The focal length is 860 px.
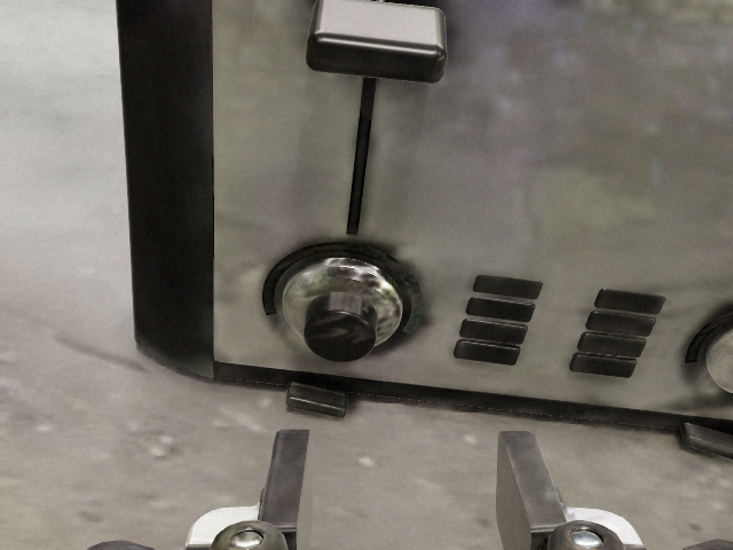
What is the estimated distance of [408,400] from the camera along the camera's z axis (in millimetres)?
310

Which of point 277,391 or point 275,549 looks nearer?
point 275,549

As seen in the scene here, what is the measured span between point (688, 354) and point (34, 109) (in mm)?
325

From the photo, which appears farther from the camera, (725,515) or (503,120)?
(725,515)

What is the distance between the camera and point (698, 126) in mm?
227

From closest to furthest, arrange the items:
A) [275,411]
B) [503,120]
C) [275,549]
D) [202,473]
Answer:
[275,549] → [503,120] → [202,473] → [275,411]

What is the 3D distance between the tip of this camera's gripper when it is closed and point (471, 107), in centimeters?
9.8

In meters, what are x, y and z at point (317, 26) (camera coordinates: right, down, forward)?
(-0.011, -0.055, 0.190)

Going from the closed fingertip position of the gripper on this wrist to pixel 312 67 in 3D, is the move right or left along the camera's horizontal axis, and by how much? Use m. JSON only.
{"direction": "left", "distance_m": 0.020}

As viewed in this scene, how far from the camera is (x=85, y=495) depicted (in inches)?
10.44

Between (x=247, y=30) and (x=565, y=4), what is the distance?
7.8 cm

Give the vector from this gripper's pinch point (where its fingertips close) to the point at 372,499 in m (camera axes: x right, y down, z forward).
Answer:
(-0.006, 0.032, 0.094)

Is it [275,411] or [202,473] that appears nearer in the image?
[202,473]

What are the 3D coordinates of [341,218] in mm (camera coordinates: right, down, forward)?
(-7, -17, 253)

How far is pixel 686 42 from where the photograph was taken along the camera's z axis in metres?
0.212

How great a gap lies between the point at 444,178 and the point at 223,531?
0.133 meters

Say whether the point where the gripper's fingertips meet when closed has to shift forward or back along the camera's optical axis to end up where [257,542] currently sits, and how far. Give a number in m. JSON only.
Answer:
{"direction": "back", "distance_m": 0.049}

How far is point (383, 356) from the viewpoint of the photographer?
0.954 ft

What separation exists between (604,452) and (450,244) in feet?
0.339

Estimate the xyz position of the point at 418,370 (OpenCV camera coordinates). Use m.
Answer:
(0.018, 0.033, 0.294)

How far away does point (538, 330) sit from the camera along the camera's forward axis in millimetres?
279

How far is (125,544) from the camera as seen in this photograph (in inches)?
5.26

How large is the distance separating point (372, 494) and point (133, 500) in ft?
0.248

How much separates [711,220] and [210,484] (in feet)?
0.568

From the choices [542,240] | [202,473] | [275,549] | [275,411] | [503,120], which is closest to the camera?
[275,549]

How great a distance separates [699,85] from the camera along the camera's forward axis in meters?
0.220

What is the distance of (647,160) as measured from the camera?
0.235 metres
